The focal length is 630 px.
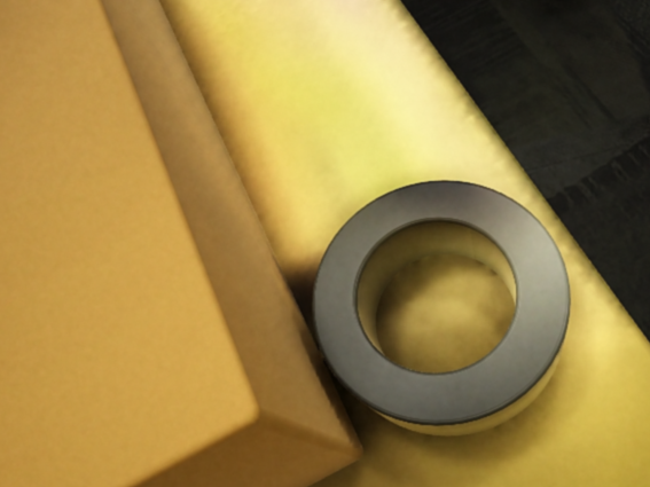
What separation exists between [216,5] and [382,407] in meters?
0.145

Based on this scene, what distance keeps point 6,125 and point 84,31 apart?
0.023 metres

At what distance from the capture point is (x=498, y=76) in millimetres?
932

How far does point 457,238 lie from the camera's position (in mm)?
138

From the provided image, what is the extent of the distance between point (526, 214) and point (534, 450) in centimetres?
4.8

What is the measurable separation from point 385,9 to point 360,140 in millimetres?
44

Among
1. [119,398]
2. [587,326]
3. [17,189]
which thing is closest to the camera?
[119,398]

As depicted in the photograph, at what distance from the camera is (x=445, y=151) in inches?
6.28

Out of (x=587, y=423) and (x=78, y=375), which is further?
(x=587, y=423)

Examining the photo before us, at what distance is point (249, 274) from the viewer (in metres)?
0.120

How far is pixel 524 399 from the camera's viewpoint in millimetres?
119

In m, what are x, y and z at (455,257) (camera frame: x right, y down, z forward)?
(0.031, 0.003, 0.148)

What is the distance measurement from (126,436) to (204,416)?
0.012 meters

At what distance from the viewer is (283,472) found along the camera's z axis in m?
0.114

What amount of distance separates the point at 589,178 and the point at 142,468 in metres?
0.846

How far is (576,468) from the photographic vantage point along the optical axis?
0.124 m

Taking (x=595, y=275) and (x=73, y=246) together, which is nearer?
(x=73, y=246)

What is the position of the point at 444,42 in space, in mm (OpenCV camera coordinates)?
(187, -315, 983)

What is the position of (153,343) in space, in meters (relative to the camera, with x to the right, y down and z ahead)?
(-0.025, 0.014, 0.090)

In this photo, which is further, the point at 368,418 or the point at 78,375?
the point at 368,418

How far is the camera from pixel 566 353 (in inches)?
5.22

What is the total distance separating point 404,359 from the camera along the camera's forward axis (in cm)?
14.2

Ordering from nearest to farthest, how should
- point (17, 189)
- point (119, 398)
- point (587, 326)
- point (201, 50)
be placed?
point (119, 398), point (17, 189), point (587, 326), point (201, 50)
